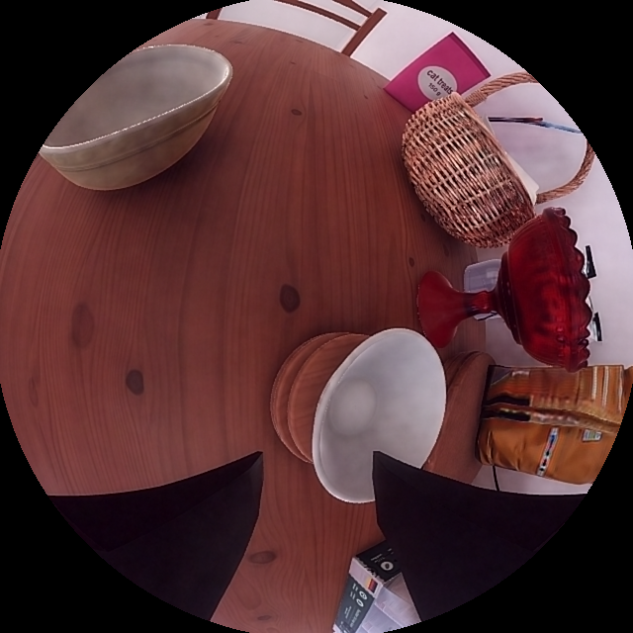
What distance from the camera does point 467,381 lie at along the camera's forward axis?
0.17 meters

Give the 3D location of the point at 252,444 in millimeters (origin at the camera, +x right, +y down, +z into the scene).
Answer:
(-37, 75, 112)

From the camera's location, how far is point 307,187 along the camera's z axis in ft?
0.48

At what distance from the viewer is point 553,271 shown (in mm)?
70

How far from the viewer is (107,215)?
81 millimetres

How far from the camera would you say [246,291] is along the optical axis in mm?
121

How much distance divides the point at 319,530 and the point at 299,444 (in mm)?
107

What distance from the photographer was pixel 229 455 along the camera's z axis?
0.344ft

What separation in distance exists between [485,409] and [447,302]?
13.4cm

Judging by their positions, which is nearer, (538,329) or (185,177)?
(538,329)

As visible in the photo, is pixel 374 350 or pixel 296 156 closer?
pixel 374 350

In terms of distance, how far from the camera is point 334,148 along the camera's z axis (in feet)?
0.54

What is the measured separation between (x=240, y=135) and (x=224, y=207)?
73mm

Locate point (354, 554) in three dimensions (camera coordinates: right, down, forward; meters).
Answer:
(0.039, 0.247, 0.133)

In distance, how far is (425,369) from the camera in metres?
0.11

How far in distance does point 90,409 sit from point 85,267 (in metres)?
0.08

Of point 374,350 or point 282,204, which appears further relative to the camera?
point 282,204
